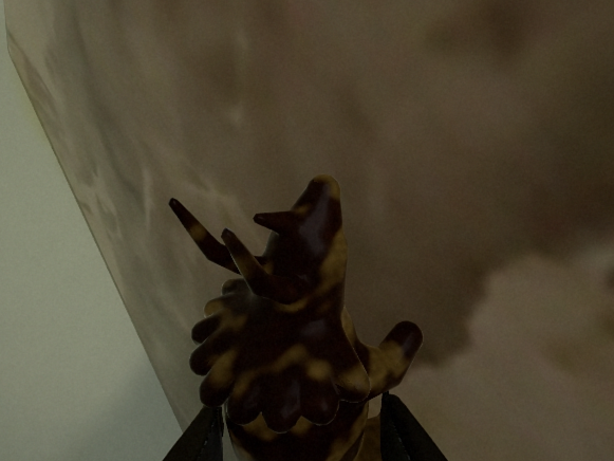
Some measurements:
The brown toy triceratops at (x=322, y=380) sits 6.3 cm from the camera.
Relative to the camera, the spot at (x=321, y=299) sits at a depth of 7.0 cm.
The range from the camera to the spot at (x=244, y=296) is 8.1 cm.
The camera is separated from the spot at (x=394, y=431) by 7.6 cm.
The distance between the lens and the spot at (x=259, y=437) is 7.5 cm.
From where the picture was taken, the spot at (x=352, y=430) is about 7.9 cm away.
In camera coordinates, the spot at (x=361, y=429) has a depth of 8.3 cm.
